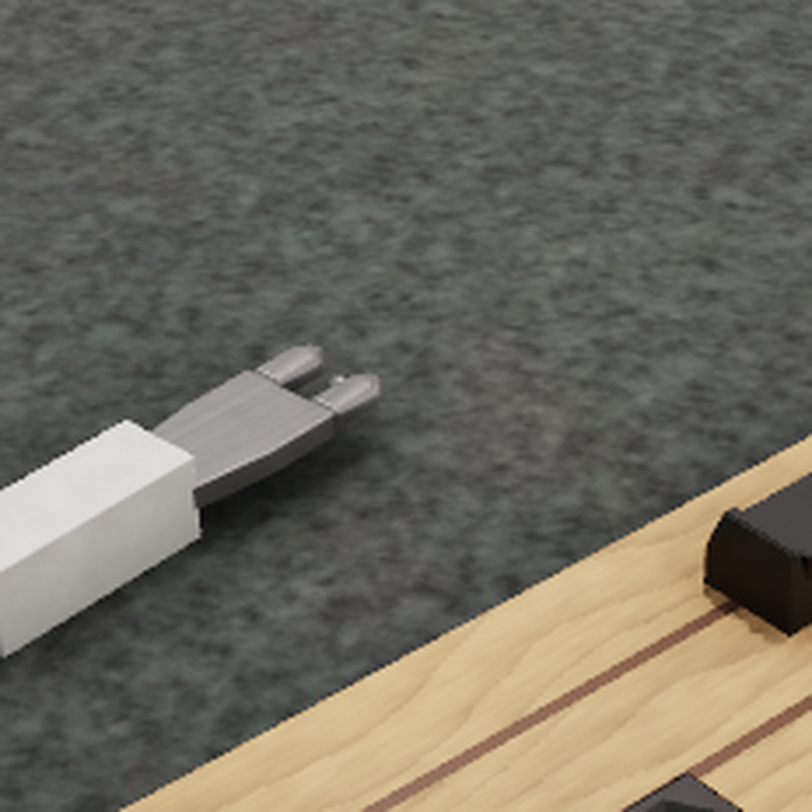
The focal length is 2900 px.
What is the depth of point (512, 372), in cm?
31.2
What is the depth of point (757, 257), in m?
0.332
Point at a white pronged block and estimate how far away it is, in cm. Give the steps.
Position in the image: (68, 523)
Edge pixels: (115, 424), (188, 545)
Span in pixels = sqrt((188 - 115)^2 + (545 - 424)^2) = 141 px
Actual span: about 1.4 cm
Distance from the camera = focal length * actual span / span in pixels = 2900 * 1.4 / 141 = 28.8 cm
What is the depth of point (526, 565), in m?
0.285
